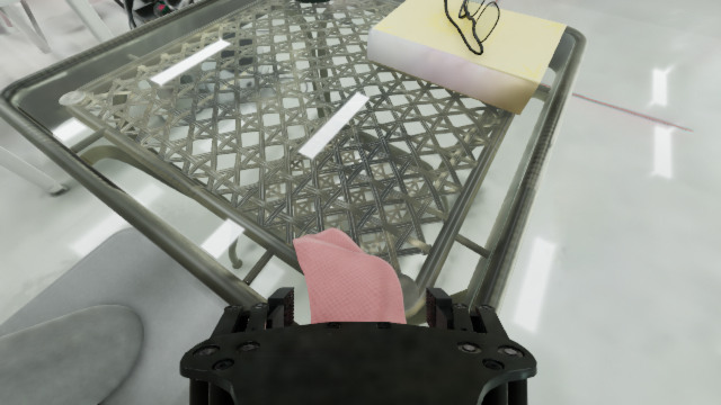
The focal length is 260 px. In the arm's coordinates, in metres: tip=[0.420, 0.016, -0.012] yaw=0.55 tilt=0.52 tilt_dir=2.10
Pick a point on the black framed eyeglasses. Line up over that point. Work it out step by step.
Black framed eyeglasses: at (487, 27)
Going straight down, the gripper lands at: (359, 311)
Offset right in the picture ≈ 0.156 m
Offset up in the picture ≈ 0.324 m
Picture right, in the arm's axes = (cos(yaw), sin(yaw)) = (cos(0.55), sin(0.55)) = (0.853, 0.523)
Picture up, in the arm's axes = (-sin(yaw), cos(yaw)) = (-0.523, 0.853)
Move = offset right × picture right + offset up × picture up = 0.156 × (0.853, 0.523) + 0.324 × (-0.523, 0.853) = (-0.036, 0.358) m
Goal = tip + move = (0.420, 0.016) + (-0.036, 0.358) = (0.384, 0.374) m
Length of the move = √((-0.036)² + 0.358²) = 0.360 m
Lined up before the move (within 0.02 m)? 0.360 ≥ 0.02, so no
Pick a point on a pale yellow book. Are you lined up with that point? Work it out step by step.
Pale yellow book: at (429, 55)
Going straight down, the gripper lands at: (359, 311)
Offset right in the picture ≈ 0.090 m
Offset up in the picture ≈ 0.312 m
Picture right, in the arm's axes = (cos(yaw), sin(yaw)) = (cos(0.55), sin(0.55)) = (0.853, 0.523)
Picture up, in the arm's axes = (-sin(yaw), cos(yaw)) = (-0.523, 0.853)
Move = offset right × picture right + offset up × picture up = 0.090 × (0.853, 0.523) + 0.312 × (-0.523, 0.853) = (-0.086, 0.313) m
Goal = tip + move = (0.420, 0.016) + (-0.086, 0.313) = (0.334, 0.329) m
Length of the move = √((-0.086)² + 0.313²) = 0.325 m
Lined up (within 0.02 m)? 0.325 ≥ 0.02, so no
